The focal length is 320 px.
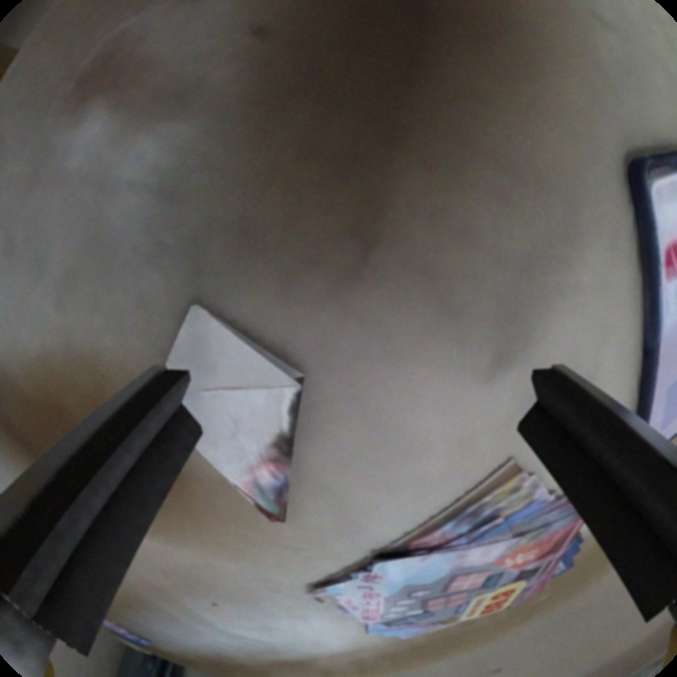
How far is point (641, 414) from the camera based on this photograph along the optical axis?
0.346 feet

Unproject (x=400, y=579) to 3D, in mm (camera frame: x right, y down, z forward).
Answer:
(34, 131, 137)

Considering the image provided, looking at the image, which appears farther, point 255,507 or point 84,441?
point 255,507

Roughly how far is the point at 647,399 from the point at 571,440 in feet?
0.324

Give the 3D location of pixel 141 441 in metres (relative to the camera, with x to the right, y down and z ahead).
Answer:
(-0.039, 0.021, 0.053)

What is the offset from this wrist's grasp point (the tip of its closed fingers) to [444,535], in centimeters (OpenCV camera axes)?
(4.5, 8.5, 3.3)

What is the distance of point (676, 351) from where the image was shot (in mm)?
90

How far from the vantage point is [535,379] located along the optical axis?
7.4 cm

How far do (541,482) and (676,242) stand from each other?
0.411 feet

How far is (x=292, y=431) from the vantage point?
0.100 meters

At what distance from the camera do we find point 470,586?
0.480 ft

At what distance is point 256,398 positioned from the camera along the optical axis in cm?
9.8

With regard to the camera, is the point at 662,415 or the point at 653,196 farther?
the point at 662,415

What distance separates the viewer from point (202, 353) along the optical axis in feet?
0.315

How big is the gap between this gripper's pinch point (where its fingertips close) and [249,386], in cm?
3.6

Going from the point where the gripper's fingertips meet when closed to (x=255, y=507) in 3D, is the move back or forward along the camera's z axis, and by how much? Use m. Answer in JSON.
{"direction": "forward", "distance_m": 0.024}

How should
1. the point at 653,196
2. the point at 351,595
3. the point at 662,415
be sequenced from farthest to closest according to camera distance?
the point at 351,595, the point at 662,415, the point at 653,196

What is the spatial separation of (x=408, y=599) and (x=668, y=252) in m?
0.227

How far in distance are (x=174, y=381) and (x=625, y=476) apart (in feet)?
0.328

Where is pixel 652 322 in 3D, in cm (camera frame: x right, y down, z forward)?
(13.2, -0.7, 8.8)

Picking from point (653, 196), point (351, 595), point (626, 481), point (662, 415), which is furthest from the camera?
point (351, 595)

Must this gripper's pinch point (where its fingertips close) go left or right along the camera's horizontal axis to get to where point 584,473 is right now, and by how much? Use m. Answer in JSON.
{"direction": "right", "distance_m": 0.048}

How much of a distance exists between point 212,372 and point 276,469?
0.138 feet

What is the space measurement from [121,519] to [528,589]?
0.898ft

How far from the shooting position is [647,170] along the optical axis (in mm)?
66

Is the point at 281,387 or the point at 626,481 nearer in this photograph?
the point at 626,481

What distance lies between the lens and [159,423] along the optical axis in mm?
63
